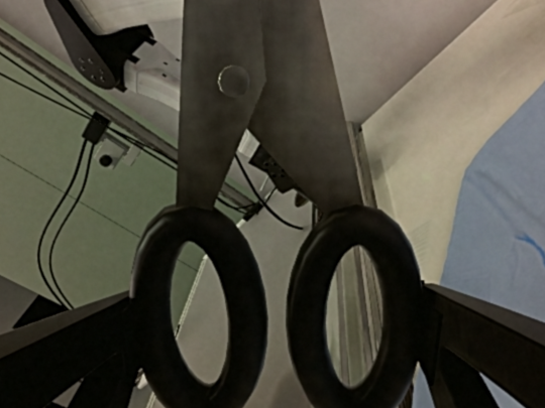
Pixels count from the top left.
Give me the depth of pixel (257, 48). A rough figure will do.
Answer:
6 centimetres.
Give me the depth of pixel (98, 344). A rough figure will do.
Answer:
7 centimetres.
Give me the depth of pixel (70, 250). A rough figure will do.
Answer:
163 centimetres.
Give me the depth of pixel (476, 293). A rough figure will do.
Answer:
28 centimetres.
